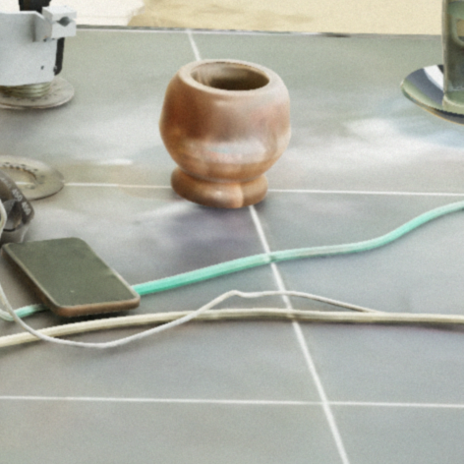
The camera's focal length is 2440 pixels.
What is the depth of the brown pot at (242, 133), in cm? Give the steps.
Actual size ~ 13.9 cm
Edge pixels: (224, 59), (224, 208)
Apparent size = 208 - 59 = 149 px
Depth = focal length * actual size / apparent size = 2440 * 13.9 / 149 = 227.6 cm
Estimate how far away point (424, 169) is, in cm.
227.7
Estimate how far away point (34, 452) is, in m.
1.765
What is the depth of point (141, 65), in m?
2.496
